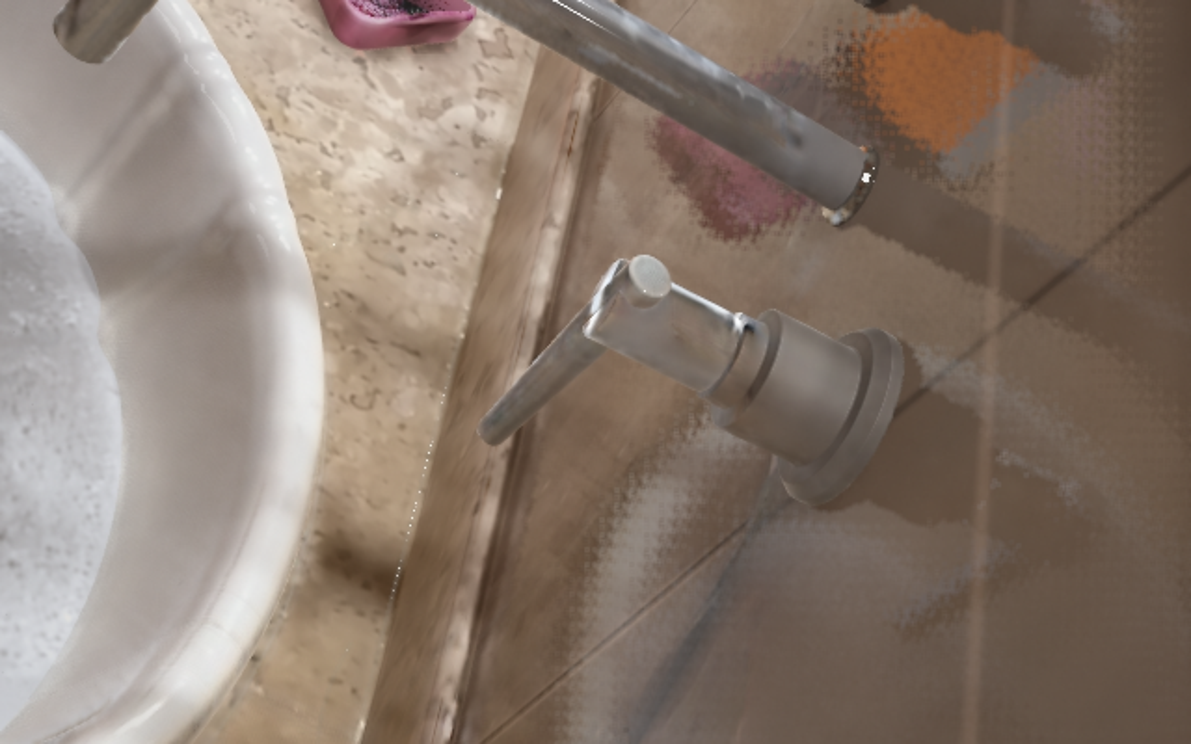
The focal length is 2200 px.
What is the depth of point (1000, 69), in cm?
59.2
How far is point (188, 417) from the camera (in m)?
0.891
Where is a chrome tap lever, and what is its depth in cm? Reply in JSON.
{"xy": [631, 317], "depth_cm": 54.9}
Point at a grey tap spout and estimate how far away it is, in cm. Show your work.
Location: (752, 119)
Edges: (659, 111), (695, 51)
Apparent span = sqrt((695 - 659)^2 + (111 - 51)^2) = 70 px
Physical span ≈ 2.0 cm
Depth = focal length * physical span / apparent span = 2200 * 2.0 / 70 = 62.9 cm
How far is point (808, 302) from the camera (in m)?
0.641
